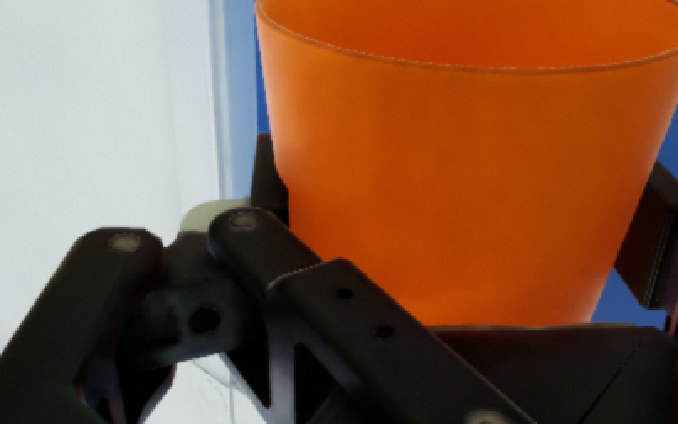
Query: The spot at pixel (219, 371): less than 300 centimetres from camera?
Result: Yes.
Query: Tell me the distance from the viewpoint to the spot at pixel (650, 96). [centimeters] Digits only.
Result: 11.1
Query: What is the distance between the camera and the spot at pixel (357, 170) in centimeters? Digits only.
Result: 11.7
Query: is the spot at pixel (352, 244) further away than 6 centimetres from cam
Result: Yes.
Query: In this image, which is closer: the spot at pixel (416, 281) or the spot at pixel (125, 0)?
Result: spot at pixel (416, 281)
